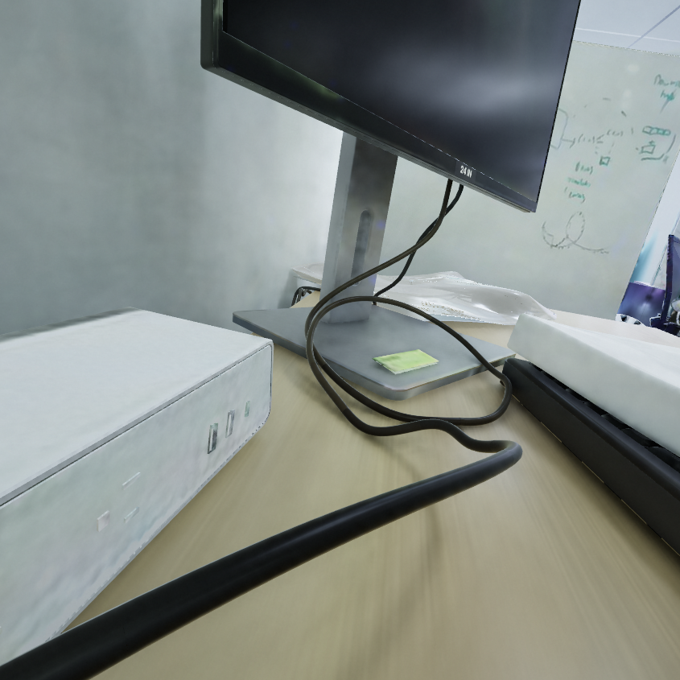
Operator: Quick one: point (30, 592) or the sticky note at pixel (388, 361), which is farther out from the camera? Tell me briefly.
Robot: It's the sticky note at pixel (388, 361).
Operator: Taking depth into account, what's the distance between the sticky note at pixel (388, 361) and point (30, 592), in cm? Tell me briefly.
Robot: Around 27.6cm.
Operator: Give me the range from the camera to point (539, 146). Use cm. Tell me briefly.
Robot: Estimated at 52.8cm.
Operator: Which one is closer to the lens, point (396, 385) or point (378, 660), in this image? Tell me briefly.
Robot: It's point (378, 660).
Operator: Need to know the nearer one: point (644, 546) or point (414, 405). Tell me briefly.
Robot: Point (644, 546) is closer.
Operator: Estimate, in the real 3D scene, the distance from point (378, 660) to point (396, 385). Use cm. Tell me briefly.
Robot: Estimated: 19.9cm.
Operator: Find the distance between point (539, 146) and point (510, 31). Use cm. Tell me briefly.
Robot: Around 17.9cm.
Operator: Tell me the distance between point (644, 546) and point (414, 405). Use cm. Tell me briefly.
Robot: Straight line: 15.2cm.
